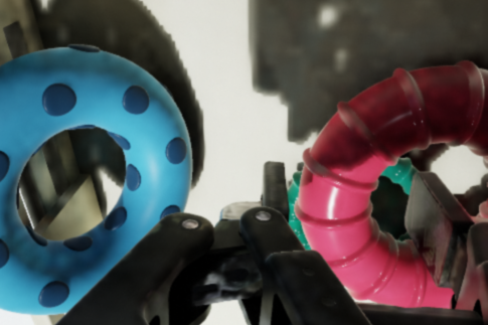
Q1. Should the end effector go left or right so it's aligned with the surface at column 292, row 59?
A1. I'd say left.

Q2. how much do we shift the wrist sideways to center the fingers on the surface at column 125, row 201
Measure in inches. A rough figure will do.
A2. 3 inches to the left, roughly.

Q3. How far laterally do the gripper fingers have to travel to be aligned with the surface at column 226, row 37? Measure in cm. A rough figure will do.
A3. Roughly 4 centimetres to the left for the surface at column 226, row 37.

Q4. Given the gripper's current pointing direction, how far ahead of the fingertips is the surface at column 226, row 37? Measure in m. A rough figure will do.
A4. That'd be 0.03 metres.

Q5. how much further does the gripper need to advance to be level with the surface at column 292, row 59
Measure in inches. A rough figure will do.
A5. 1 inch.

